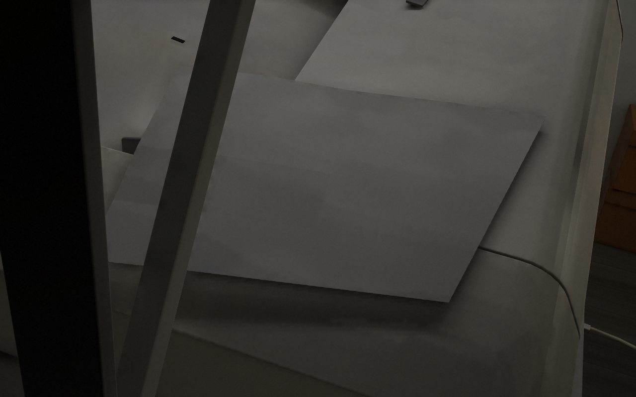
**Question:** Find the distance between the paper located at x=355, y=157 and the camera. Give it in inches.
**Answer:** 16.6

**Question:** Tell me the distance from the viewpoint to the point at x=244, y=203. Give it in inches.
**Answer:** 15.5

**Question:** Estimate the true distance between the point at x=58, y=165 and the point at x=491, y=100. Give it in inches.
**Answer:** 14.3

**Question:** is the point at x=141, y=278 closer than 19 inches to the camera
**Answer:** yes

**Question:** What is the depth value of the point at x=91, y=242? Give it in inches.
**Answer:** 6.5

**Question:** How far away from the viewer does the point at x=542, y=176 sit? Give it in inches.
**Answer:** 16.3

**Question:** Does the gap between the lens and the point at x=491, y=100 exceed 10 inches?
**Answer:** yes

